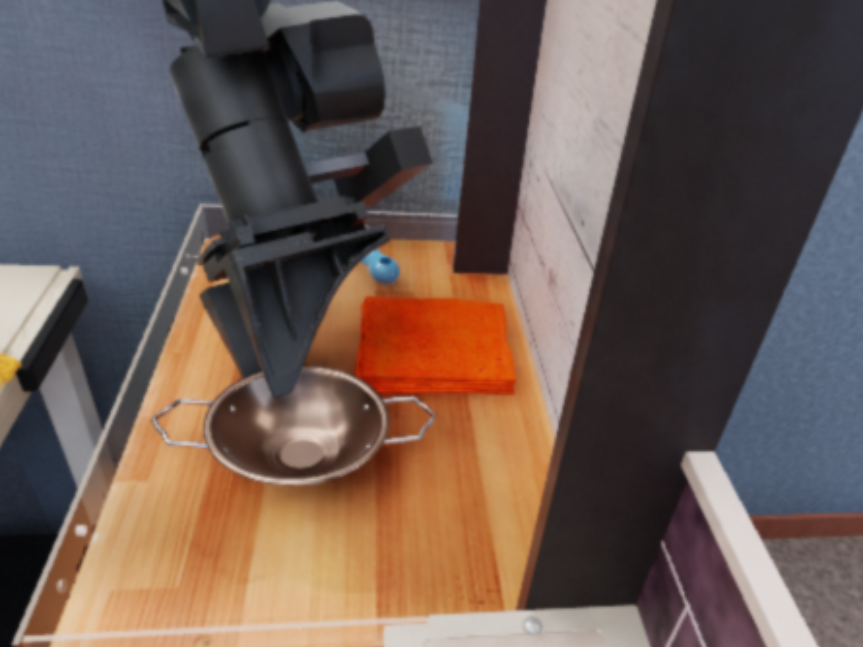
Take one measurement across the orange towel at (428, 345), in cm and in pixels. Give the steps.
Actual span ≈ 10.8 cm
Opposite edges: (359, 344), (509, 347)
Apparent span = sqrt((509 - 359)^2 + (347 - 344)^2) = 150 px
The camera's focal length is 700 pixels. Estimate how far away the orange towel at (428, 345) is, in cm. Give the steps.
Depth = focal length * actual span / apparent span = 700 * 10.8 / 150 = 50.4 cm
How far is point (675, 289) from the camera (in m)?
0.22
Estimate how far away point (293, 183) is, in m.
0.42
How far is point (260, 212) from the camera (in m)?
0.41
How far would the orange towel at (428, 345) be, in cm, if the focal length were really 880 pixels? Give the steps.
Depth = focal length * actual span / apparent span = 880 * 10.8 / 150 = 63.4 cm
